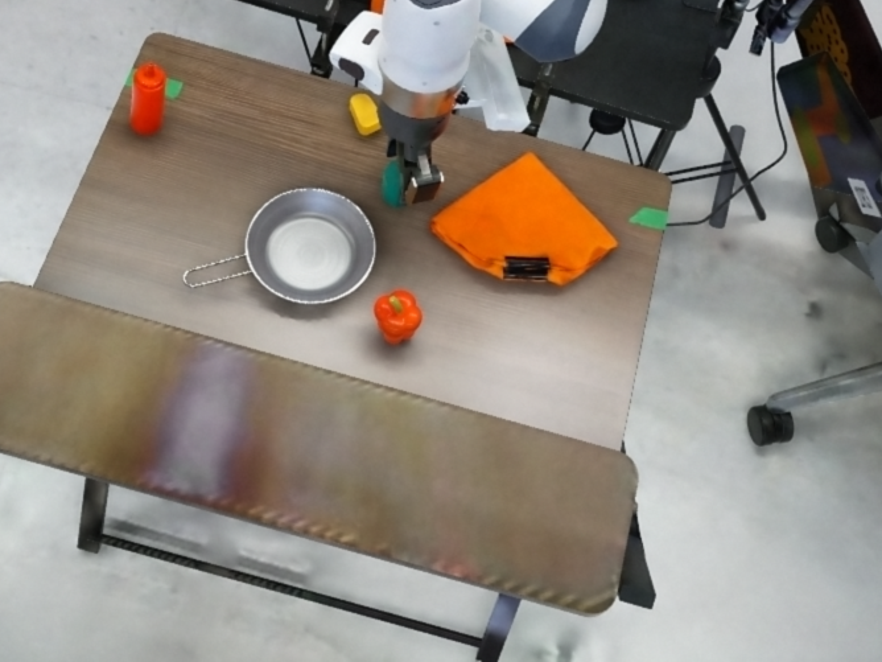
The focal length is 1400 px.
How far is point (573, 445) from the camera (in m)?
1.292
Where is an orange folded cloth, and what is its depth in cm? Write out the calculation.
Position in the image: (540, 218)
Endpoints: (477, 186), (568, 281)
Span in the image = √((568 − 477)² + (281 − 186)²) = 132 px
True span ≈ 14.9 cm
Depth = focal length × true span ÷ span in the image = 1400 × 14.9 ÷ 132 = 158.0 cm
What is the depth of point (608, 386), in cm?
146.9
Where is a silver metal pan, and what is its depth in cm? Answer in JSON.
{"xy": [333, 241], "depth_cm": 150.8}
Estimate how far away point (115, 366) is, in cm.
127.1
